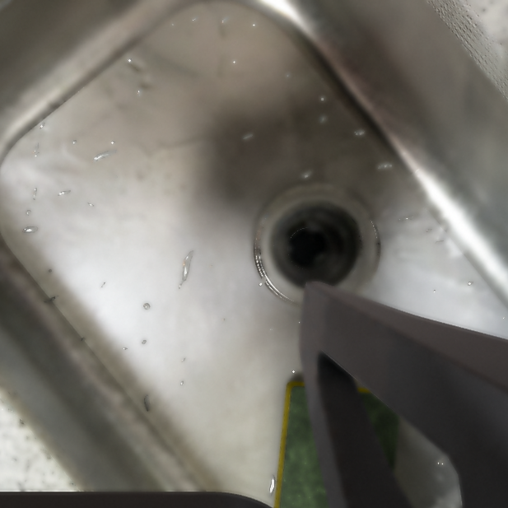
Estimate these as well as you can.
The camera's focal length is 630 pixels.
if the hand moves 53 centimeters straight ahead, does it still fall short of the point at [376, 248]
Answer yes or no.
no
The point at [376, 248] is on the left or the right of the end effector?
right
